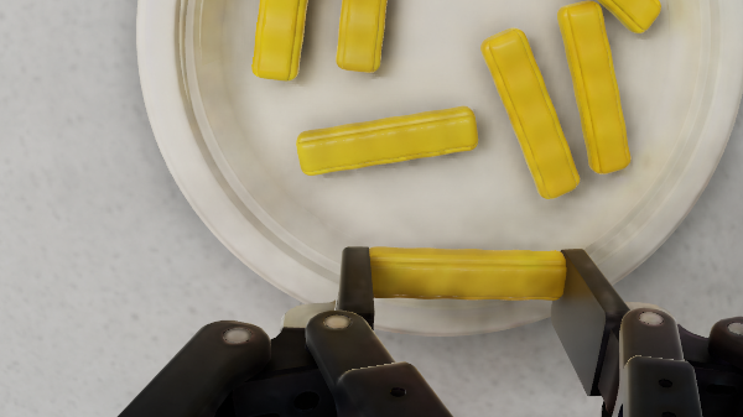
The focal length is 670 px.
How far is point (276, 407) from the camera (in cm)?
11.9
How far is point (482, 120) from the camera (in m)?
0.198
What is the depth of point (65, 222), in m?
0.216
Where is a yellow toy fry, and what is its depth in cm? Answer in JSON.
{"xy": [321, 150], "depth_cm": 19.2}
